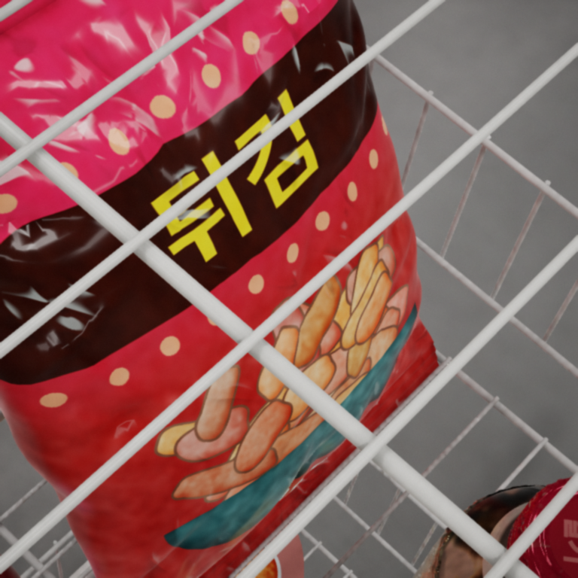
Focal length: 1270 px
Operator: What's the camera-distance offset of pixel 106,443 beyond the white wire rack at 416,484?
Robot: 16.9 centimetres
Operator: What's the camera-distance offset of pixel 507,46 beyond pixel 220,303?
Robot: 116.8 centimetres
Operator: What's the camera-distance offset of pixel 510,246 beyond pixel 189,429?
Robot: 87.6 centimetres
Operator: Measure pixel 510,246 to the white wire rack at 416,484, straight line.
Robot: 107.4 centimetres
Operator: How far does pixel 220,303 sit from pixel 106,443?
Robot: 16.7 centimetres
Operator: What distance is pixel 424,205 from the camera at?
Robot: 124.3 centimetres
